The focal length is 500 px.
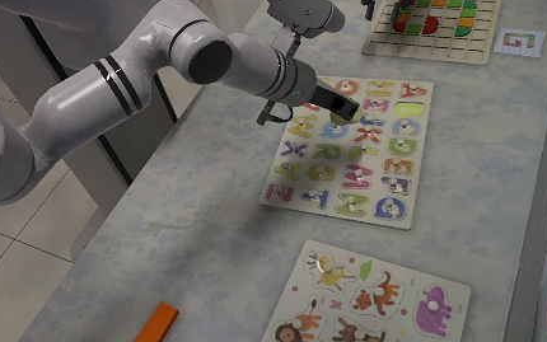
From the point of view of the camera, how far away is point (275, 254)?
0.73 metres

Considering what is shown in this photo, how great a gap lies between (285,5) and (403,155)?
13.57 inches

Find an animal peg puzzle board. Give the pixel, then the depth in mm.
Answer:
(290,303), 677 mm

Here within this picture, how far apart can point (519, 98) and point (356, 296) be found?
436mm

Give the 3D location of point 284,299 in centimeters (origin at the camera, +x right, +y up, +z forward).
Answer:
(1.4, -17.2, 68.1)

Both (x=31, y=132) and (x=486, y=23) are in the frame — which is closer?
(x=31, y=132)

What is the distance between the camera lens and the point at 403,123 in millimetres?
818

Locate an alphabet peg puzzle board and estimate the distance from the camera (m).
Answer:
[402,108], 0.859 m

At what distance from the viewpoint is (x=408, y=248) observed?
0.70 metres

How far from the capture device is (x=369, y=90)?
89.3cm

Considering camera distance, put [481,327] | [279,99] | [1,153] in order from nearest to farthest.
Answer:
[1,153]
[279,99]
[481,327]

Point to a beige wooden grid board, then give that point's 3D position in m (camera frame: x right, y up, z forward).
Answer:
[439,43], at (0.307, 0.237, 0.942)

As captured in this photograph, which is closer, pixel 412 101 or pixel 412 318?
pixel 412 318

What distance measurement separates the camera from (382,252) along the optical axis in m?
0.71

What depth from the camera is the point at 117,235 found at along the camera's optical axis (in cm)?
79.9

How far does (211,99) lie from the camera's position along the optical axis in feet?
3.15

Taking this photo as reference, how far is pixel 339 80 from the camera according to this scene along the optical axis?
923 mm

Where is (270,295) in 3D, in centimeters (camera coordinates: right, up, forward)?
(-0.5, -17.1, 69.5)

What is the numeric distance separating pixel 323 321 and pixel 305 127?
339 millimetres

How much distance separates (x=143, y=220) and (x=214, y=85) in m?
0.32
